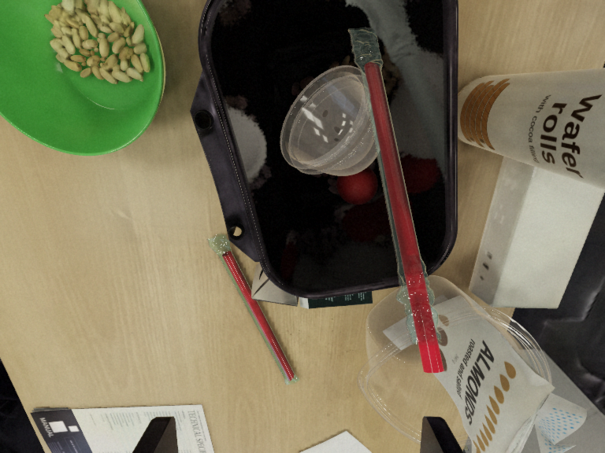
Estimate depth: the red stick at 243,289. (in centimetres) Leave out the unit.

39.8

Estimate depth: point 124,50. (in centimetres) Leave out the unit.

29.4

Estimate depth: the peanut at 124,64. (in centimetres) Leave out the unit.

29.9

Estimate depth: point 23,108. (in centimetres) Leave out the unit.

27.8

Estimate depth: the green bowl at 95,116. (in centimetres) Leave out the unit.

31.5

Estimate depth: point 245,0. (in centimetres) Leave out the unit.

17.0

